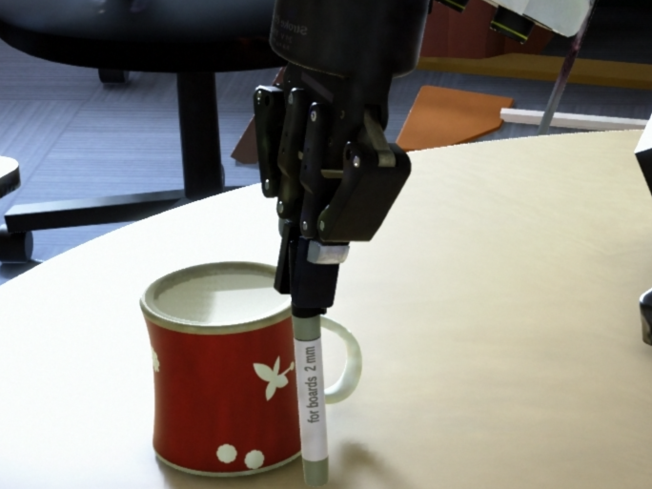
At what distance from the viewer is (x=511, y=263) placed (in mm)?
1666

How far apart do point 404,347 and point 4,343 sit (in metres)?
0.26

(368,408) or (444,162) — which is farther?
(444,162)

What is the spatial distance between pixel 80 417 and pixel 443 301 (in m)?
0.27

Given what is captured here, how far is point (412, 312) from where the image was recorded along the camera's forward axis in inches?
63.06

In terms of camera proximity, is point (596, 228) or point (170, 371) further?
point (596, 228)

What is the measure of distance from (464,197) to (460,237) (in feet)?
0.24

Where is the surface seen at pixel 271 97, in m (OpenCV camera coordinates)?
(-0.028, -0.075, 1.287)

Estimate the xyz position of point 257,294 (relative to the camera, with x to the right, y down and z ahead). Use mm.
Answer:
(-38, 28, 1412)

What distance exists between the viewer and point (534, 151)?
1858 mm

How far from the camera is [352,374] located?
1.47 metres

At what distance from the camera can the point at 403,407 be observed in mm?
1477

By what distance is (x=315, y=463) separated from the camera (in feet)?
4.31

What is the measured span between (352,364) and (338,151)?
0.26 m

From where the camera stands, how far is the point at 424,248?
169.7 cm

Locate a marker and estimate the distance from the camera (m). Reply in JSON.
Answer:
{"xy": [315, 420], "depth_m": 1.305}

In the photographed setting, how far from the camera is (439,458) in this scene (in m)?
1.42

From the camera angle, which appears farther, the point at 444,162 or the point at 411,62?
the point at 444,162
